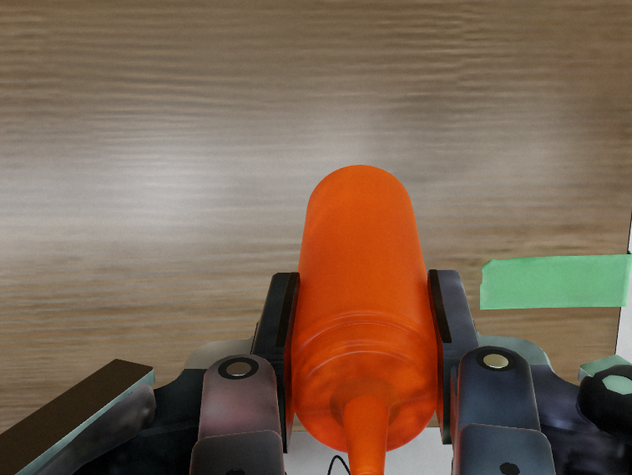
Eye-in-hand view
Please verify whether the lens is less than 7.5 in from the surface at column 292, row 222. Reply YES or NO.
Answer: NO
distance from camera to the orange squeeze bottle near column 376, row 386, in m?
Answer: 0.124 m
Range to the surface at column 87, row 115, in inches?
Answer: 9.6 in
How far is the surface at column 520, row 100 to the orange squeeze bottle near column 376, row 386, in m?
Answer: 0.148 m
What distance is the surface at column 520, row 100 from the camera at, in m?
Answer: 0.232 m
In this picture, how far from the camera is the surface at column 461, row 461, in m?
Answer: 0.082 m
